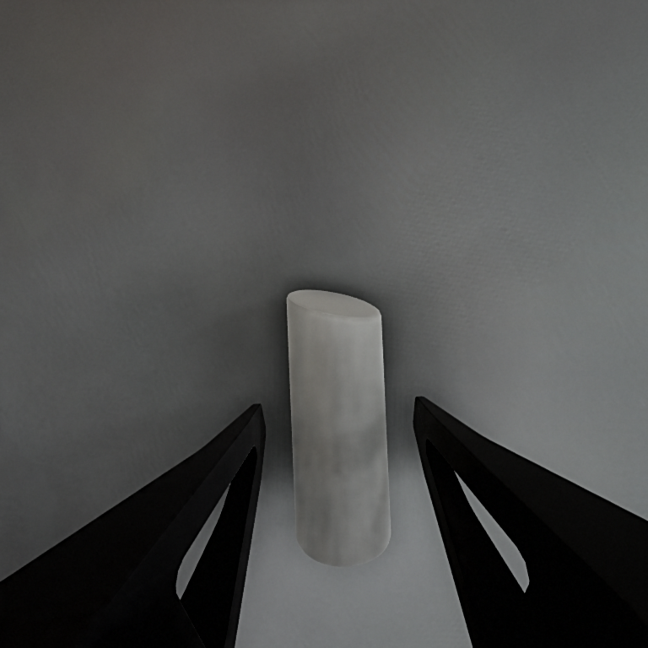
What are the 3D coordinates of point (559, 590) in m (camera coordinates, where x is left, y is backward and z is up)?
(-0.035, -0.045, -0.039)

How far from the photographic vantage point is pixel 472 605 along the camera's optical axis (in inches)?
2.93

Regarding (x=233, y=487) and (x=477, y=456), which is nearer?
(x=477, y=456)

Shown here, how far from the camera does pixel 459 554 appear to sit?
81 mm

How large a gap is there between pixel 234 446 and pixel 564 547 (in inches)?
2.75

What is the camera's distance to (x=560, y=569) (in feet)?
0.145

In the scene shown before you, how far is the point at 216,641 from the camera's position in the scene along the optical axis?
7.2cm

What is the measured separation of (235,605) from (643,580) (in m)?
0.086

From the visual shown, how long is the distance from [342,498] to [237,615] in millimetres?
39

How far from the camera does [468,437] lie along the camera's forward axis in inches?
2.99

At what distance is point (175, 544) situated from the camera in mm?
53

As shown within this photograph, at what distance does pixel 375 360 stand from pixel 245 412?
4.6 cm

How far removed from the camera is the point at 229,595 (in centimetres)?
7.8

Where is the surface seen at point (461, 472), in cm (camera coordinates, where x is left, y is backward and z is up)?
(-3.3, -7.4, -3.6)

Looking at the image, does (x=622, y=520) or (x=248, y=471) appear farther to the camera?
(x=248, y=471)

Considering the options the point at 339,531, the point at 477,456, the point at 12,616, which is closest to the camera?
the point at 12,616

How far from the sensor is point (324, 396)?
0.095 m
